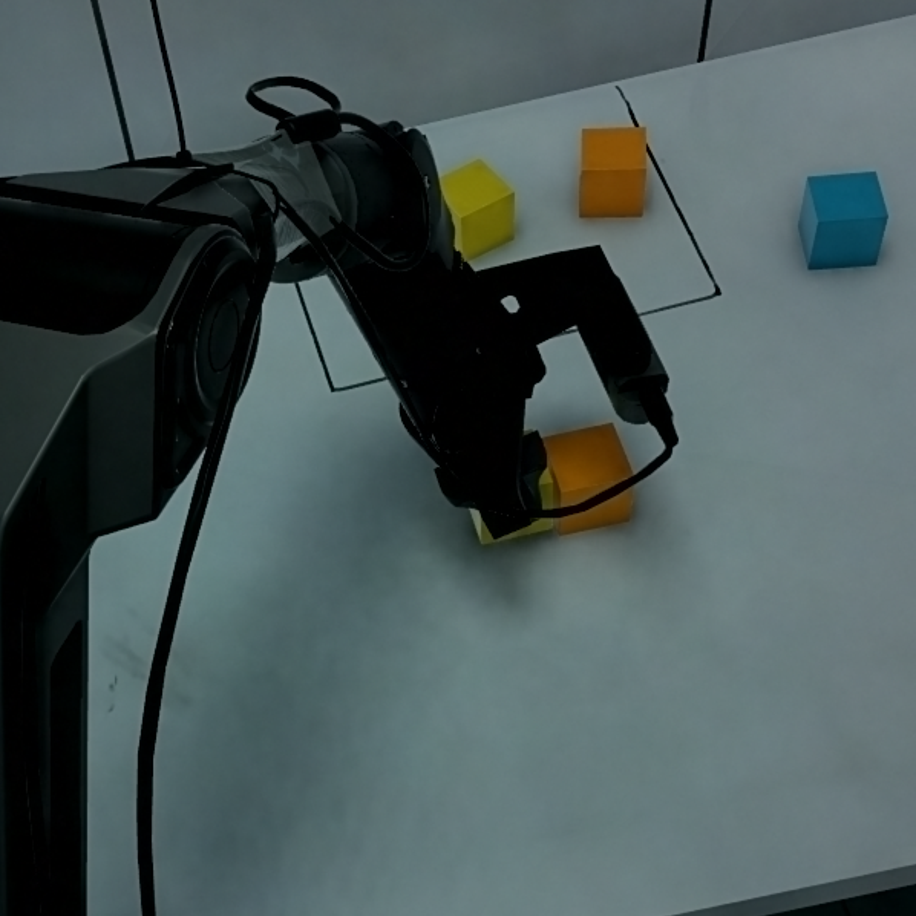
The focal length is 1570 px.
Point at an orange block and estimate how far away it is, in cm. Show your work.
Position in the image: (622, 189)
Endpoints: (612, 127), (612, 217)
Size in the image = 217 - 127 = 90 px
True size ≈ 5.6 cm
Distance from the camera = focal length × true size / size in the image = 1570 × 5.6 / 90 = 97.7 cm
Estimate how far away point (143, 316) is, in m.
0.433
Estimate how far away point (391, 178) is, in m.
0.646
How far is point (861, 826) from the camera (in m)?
0.755
